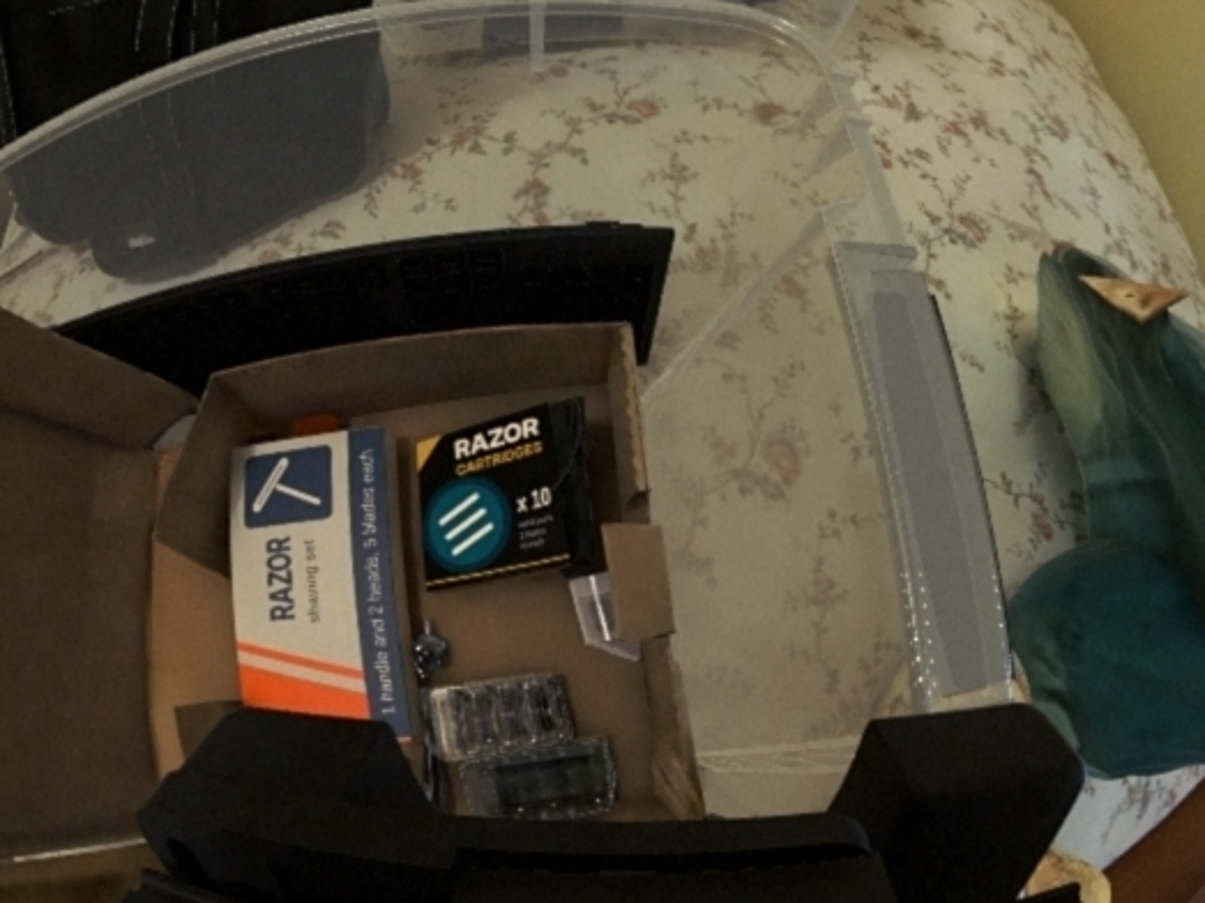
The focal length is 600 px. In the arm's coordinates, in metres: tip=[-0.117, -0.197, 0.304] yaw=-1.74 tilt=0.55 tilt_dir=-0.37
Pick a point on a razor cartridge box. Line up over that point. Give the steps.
Razor cartridge box: at (498, 494)
Going straight down, the gripper lands at: (598, 717)
Offset right in the image ≈ -0.059 m
Offset up in the image ≈ 0.132 m
Image right, in the arm's axes = (cos(yaw), sin(yaw)) = (cos(-1.74), sin(-1.74)) = (-0.168, -0.986)
Image up, in the arm's axes = (-sin(yaw), cos(yaw)) = (0.986, -0.168)
Move = offset right × image right + offset up × image up = -0.059 × (-0.168, -0.986) + 0.132 × (0.986, -0.168) = (0.140, 0.036) m
Target = tip + move = (-0.117, -0.197) + (0.140, 0.036) = (0.023, -0.161) m
Distance to move = √(0.140² + 0.036²) = 0.145 m
Lined up before the move (within 0.02 m)? 0.145 ≥ 0.02, so no
